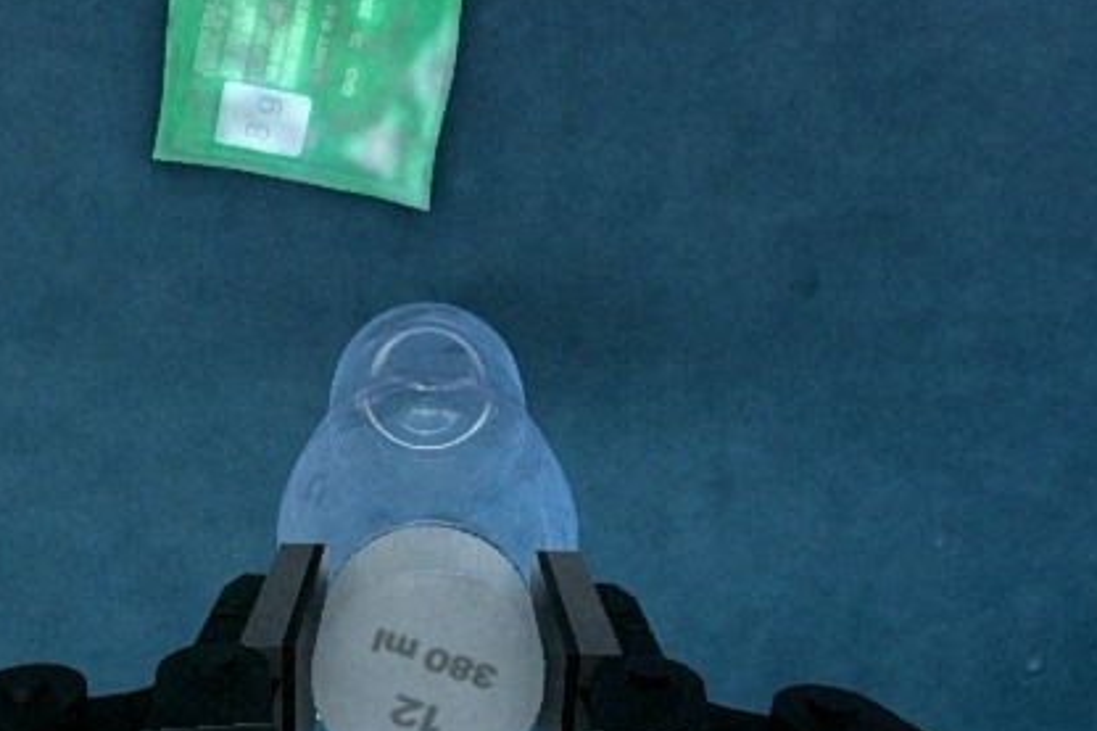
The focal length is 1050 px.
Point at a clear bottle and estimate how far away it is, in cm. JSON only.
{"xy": [436, 405], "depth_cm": 18.1}
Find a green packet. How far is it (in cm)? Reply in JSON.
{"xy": [370, 38], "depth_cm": 35.0}
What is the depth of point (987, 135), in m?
0.366
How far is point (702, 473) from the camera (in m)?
0.397
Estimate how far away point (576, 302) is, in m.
0.381
